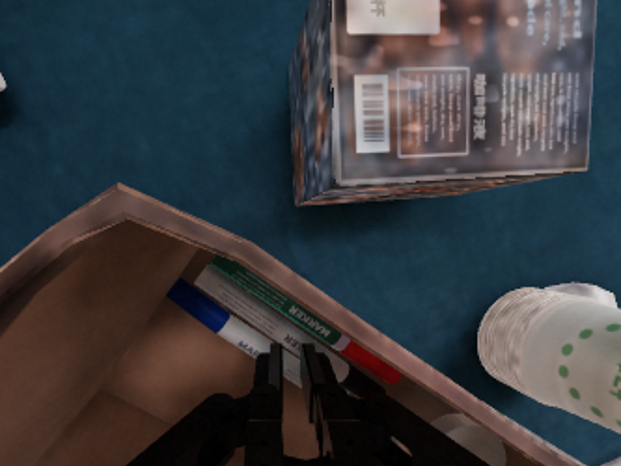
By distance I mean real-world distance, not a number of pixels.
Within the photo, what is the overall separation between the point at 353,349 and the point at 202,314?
9.6 centimetres

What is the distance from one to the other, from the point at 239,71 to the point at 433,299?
0.640ft

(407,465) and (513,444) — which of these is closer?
(513,444)

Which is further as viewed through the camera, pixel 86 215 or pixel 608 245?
pixel 608 245

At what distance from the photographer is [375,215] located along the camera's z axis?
218 mm

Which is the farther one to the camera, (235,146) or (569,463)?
(235,146)

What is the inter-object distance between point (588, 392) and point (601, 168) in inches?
6.56

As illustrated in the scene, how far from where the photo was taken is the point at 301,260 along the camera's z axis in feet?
0.671

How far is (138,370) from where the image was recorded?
173mm

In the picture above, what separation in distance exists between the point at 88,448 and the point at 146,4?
0.791 feet

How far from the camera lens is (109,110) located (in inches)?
6.98

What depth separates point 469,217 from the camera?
0.772ft

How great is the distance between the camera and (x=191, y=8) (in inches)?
7.53

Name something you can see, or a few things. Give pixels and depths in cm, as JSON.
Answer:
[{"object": "white marker", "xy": [230, 330], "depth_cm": 17.4}, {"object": "white cylinder", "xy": [620, 362], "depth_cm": 16.4}]

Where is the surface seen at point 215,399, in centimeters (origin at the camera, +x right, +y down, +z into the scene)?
(-3.8, 6.7, 11.0)

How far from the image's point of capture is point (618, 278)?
26.7cm

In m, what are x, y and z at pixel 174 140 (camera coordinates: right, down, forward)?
(-0.084, -0.053, 0.186)

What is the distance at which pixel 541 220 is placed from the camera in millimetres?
250
